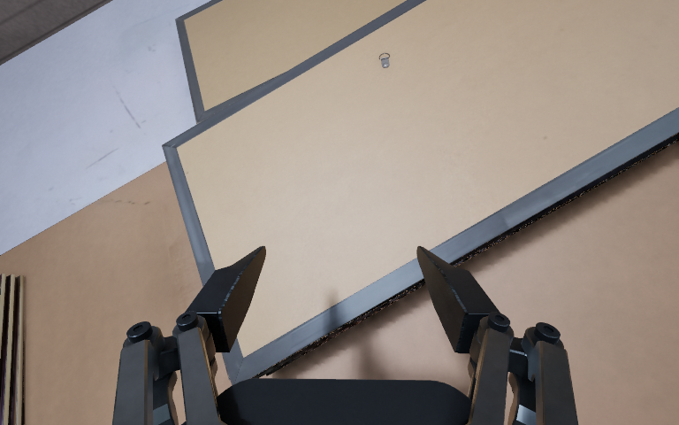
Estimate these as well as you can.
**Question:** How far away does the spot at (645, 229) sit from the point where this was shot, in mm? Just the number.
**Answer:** 298

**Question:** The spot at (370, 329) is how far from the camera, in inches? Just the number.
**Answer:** 12.7

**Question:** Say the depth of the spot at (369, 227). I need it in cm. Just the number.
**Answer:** 25.5

